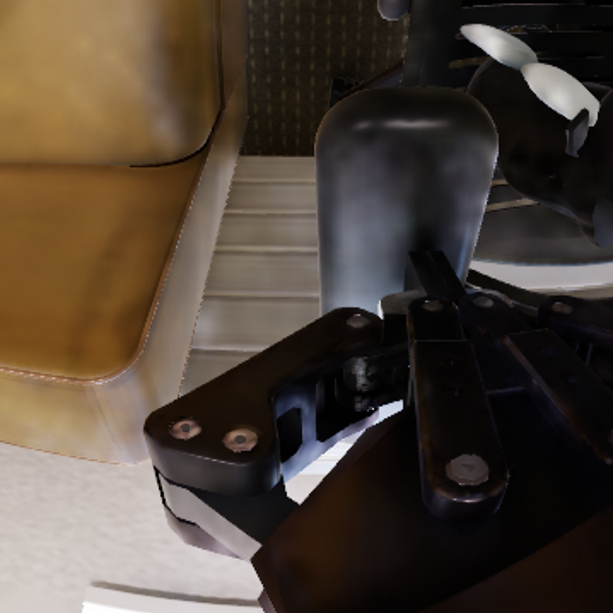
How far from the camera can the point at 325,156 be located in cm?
13.7

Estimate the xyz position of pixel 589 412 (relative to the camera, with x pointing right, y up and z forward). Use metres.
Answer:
(0.045, -0.019, 0.078)

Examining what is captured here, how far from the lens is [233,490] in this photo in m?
0.083

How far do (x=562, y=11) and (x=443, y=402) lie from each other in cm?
41.2

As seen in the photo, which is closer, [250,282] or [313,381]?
[313,381]

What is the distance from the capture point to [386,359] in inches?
4.62

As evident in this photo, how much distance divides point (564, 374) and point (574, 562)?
5.6cm

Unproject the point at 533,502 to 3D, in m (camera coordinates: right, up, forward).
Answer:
(0.032, -0.030, 0.071)

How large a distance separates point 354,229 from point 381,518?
0.096 metres

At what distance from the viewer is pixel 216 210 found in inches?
22.13

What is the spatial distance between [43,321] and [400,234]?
28.2 cm

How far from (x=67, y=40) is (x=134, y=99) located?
0.081m

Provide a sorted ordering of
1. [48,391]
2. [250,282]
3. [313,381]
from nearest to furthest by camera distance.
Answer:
[313,381], [48,391], [250,282]

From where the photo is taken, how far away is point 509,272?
0.582 metres

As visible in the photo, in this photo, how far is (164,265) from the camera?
394mm

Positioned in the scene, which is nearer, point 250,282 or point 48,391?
point 48,391

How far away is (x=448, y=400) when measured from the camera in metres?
0.085

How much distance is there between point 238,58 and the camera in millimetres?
644

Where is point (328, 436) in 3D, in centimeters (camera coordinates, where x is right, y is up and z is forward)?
(0.5, -2.9, 11.8)

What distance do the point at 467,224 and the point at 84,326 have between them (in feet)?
0.905

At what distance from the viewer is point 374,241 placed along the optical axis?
156 mm

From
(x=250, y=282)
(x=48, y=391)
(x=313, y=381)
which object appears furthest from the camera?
(x=250, y=282)
